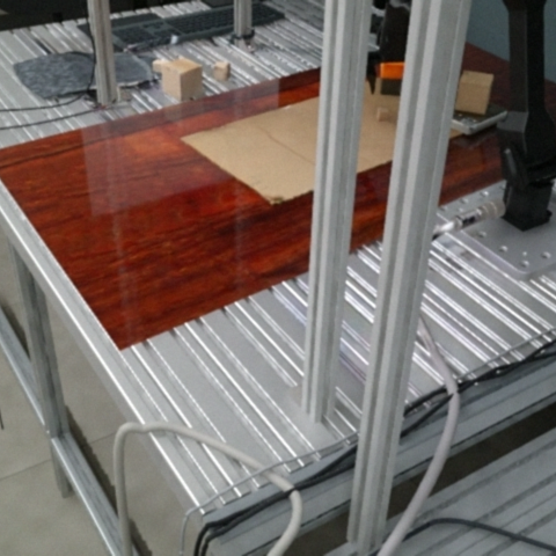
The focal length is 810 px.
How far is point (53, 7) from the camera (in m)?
2.604
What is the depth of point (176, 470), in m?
0.884
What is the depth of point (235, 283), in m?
1.162
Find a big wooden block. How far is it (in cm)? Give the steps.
Location: (187, 85)
Edges: (162, 79), (202, 79)
Span in the image = 202 − 162 = 40 px
Actual span ≈ 8.3 cm
Depth = focal length × actual span ÷ span in the image = 810 × 8.3 ÷ 40 = 168.1 cm
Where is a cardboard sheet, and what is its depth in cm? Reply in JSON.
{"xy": [289, 174], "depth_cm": 141.6}
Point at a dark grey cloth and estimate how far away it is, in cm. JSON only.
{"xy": [66, 70], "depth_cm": 172.0}
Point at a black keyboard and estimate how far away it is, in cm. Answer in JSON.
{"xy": [129, 34], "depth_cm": 190.2}
